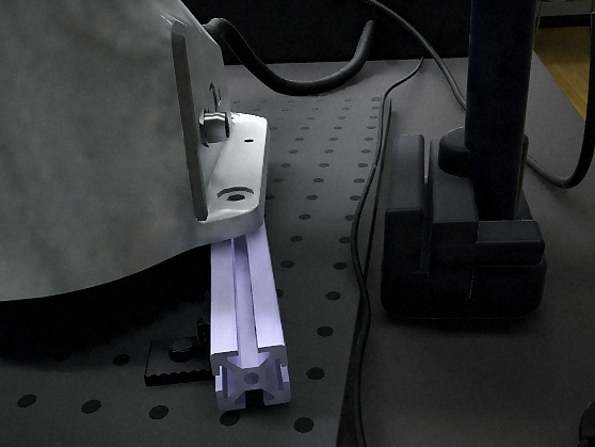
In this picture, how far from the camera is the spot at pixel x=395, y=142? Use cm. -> 31.8 centimeters
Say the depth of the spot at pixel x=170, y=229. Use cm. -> 24.6 centimeters
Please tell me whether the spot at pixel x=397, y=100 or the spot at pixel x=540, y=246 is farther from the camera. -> the spot at pixel x=397, y=100
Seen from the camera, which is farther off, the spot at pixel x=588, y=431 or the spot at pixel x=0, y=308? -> the spot at pixel x=0, y=308
